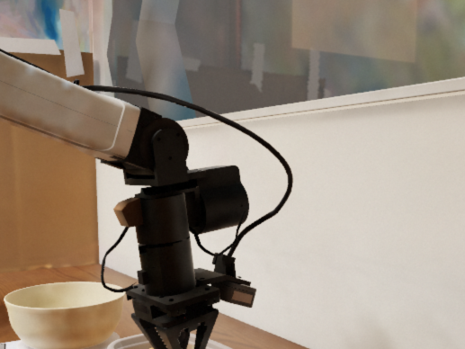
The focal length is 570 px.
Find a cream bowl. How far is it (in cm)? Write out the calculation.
Pixel: (60, 318)
Edges: (10, 320), (122, 312)
Size in pixels = √((122 − 10)² + (320 − 312)²) = 112 px
Actual size ≈ 14.9 cm
Distance = focal length × actual size / size in pixels = 570 × 14.9 / 112 = 75.8 cm
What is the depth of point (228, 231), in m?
1.077
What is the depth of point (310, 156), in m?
0.871
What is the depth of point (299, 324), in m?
0.917
